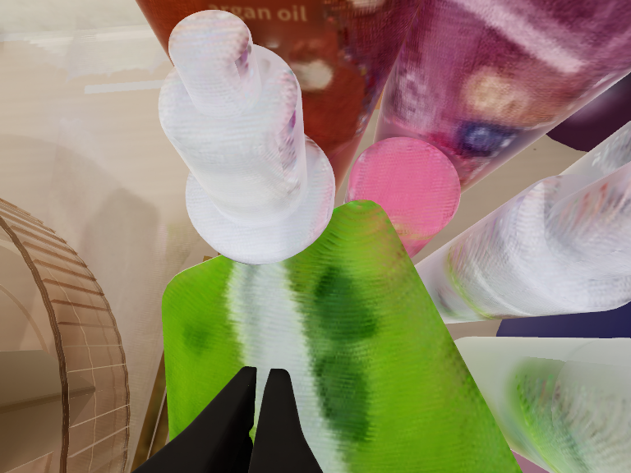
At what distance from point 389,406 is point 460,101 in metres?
0.09

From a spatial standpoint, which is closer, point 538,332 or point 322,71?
point 322,71

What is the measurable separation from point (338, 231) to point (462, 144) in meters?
0.06

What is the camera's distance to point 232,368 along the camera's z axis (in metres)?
0.09

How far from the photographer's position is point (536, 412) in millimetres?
91

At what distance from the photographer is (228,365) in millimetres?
88

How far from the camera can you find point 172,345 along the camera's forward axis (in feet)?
0.32

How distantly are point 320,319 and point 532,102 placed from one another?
0.08 meters

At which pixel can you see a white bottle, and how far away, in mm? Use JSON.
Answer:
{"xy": [261, 240], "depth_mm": 92}

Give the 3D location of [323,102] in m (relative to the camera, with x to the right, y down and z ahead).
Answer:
(0.002, -0.038, 0.098)

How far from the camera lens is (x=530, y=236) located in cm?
7.7

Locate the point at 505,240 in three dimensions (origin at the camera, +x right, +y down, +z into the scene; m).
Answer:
(0.044, 0.001, 0.081)

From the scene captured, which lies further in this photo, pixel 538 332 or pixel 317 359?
pixel 538 332

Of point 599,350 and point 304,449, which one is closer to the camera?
point 304,449

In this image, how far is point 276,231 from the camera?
0.09 meters

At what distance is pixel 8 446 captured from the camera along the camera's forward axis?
114 mm

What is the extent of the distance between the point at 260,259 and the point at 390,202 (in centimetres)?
4.4

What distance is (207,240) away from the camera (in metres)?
0.09
